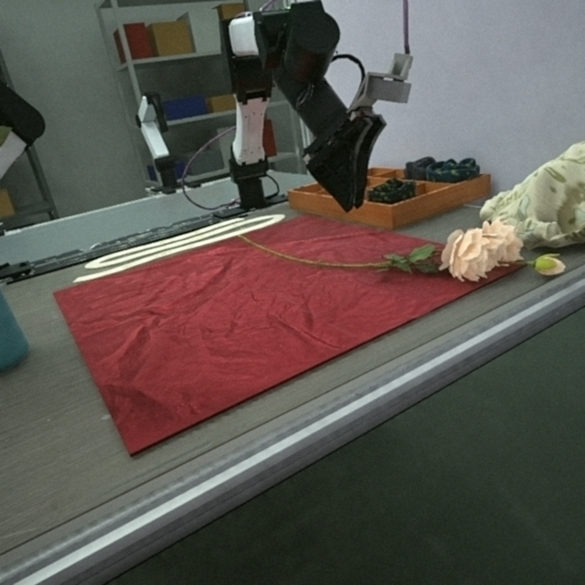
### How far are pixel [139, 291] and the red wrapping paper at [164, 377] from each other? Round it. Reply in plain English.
Straight-line distance, pixel [139, 291] to the red wrapping paper at [164, 377]: 29 centimetres.

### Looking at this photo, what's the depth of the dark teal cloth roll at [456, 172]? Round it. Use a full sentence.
The dark teal cloth roll at [456, 172] has a depth from the camera of 91 centimetres.

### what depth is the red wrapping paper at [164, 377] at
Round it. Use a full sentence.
From the lens, the red wrapping paper at [164, 377] is about 50 centimetres away.

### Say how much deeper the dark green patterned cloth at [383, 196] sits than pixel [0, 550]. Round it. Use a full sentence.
The dark green patterned cloth at [383, 196] is more remote from the camera than pixel [0, 550] by 53 centimetres.

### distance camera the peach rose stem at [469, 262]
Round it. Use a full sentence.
Looking through the camera, the peach rose stem at [469, 262] is about 58 centimetres away.

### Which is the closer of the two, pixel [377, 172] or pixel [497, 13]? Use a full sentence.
When pixel [377, 172] and pixel [497, 13] are compared by distance to the camera, the closer is pixel [497, 13].

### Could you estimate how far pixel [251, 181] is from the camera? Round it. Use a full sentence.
In this image, the depth of pixel [251, 181] is roughly 115 centimetres.

